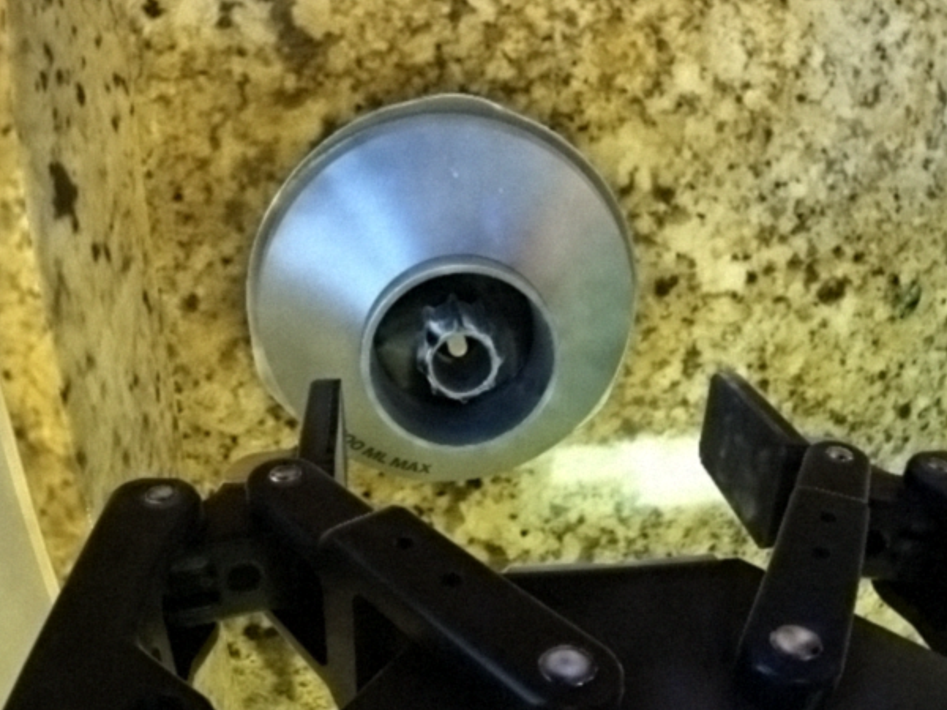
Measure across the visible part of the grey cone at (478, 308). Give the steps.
Physical span ≈ 12.9 cm
Edges: (271, 204), (616, 377)
Span in pixels = √((616 − 271)² + (377 − 204)²) = 386 px
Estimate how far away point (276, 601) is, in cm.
11.5
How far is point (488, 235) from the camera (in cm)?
21.7
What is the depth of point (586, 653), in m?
0.071
